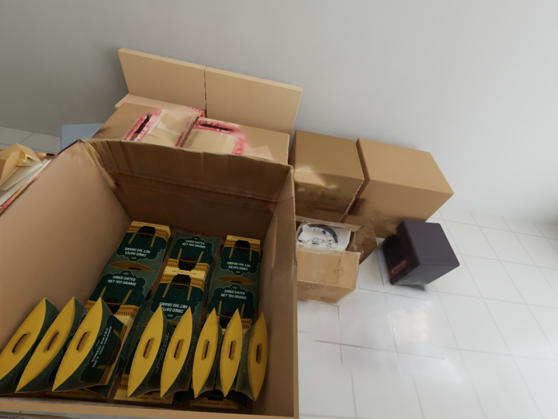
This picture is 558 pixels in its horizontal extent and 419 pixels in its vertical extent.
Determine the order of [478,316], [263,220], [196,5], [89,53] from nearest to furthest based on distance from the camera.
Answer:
1. [263,220]
2. [196,5]
3. [89,53]
4. [478,316]

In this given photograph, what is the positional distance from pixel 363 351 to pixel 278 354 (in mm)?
969

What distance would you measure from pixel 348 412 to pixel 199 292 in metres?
0.85

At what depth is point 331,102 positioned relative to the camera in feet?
4.53

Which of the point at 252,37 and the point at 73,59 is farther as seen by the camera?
the point at 73,59

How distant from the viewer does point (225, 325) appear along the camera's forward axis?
1.973ft

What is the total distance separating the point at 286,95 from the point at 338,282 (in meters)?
1.01

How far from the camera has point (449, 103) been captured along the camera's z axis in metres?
1.35

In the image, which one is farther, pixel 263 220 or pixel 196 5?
pixel 196 5

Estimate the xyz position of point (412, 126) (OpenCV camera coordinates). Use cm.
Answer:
(81.2, -50.3, 146.3)

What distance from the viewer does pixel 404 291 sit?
1.39 meters

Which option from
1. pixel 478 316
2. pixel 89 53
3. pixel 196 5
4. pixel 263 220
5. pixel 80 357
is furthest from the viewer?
pixel 478 316

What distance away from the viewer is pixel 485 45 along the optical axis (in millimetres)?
1135

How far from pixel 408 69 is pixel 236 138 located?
3.122 ft

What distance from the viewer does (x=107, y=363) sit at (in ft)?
1.57

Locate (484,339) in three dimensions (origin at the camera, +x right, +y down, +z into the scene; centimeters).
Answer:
(110.7, 69.7, 129.2)

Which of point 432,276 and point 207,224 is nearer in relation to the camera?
point 207,224

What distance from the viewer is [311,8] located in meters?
1.07

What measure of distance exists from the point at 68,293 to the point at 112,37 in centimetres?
128.1

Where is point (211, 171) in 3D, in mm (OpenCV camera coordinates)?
(-174, -98, 621)

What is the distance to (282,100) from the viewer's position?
1334 mm

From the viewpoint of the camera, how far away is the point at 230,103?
4.477 feet

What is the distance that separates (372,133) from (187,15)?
1171mm
